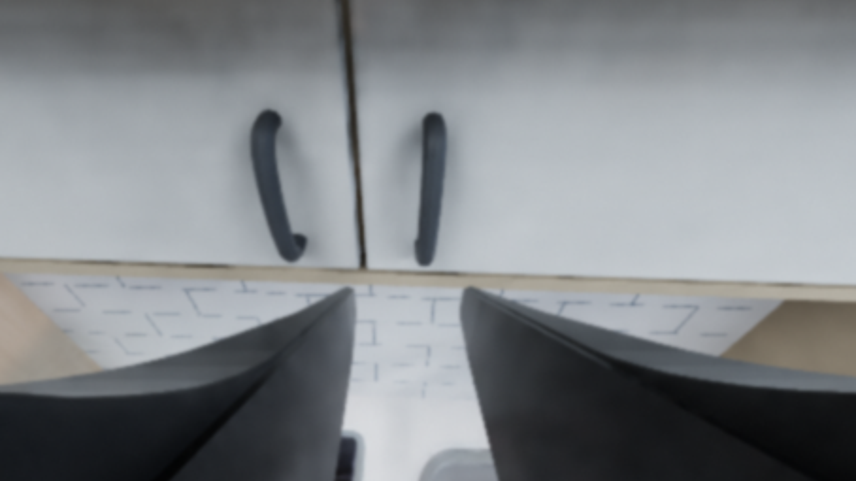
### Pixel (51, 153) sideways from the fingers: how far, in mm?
128 millimeters left

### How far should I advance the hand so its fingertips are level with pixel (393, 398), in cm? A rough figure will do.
about 13 centimeters

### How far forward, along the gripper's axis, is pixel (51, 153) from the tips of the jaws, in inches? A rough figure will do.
about 2 inches

